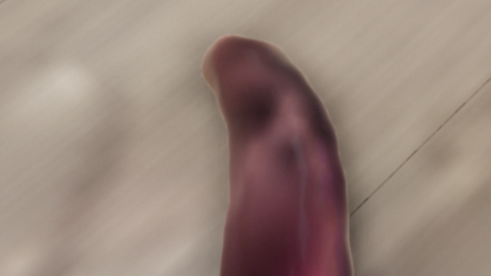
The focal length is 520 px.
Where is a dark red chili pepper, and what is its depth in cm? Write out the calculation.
Location: (272, 191)
Edges: (223, 234), (348, 232)
Size in pixels = √((348 − 223)² + (234 − 232)²) = 125 px
True size ≈ 3.4 cm
Depth = focal length × true size / size in pixels = 520 × 3.4 / 125 = 14.1 cm
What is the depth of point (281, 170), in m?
0.14
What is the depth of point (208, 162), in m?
0.17
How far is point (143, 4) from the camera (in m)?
0.20
